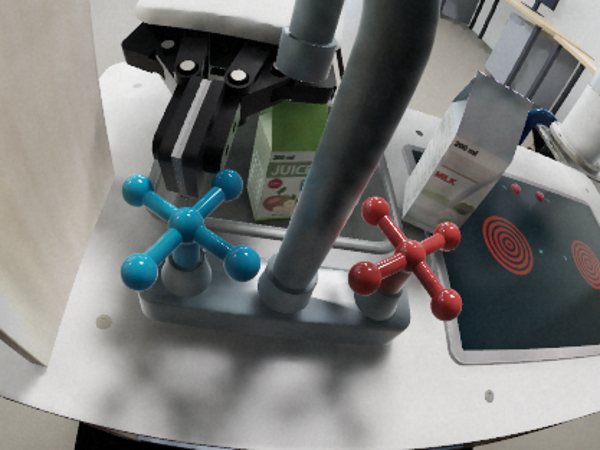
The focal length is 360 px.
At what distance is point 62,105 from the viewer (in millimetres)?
115

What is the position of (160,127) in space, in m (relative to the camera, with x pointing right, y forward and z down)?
(-0.053, 0.130, -0.039)

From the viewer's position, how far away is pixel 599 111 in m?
0.435

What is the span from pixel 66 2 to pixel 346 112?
0.362ft

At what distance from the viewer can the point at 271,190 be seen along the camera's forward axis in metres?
0.249

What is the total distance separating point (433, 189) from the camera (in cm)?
20.5

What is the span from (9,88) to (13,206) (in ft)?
0.128

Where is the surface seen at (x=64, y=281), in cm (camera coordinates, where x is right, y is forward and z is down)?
(-10.7, 14.0, 2.6)

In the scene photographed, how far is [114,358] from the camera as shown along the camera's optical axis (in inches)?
5.43

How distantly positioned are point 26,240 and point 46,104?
51 millimetres

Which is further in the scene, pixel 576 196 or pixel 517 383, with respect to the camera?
pixel 576 196

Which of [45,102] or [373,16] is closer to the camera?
[373,16]

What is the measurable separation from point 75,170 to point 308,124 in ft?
0.457

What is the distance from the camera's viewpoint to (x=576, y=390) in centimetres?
18.8

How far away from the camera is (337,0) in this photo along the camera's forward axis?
0.108 meters

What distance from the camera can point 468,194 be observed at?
200 millimetres

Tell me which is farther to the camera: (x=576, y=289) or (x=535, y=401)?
(x=576, y=289)

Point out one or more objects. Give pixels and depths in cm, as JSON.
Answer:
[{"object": "red faucet handle", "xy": [405, 262], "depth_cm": 13.5}, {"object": "white milk box", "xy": [459, 177], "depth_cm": 19.4}, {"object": "blue faucet handle", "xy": [192, 235], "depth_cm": 11.8}]
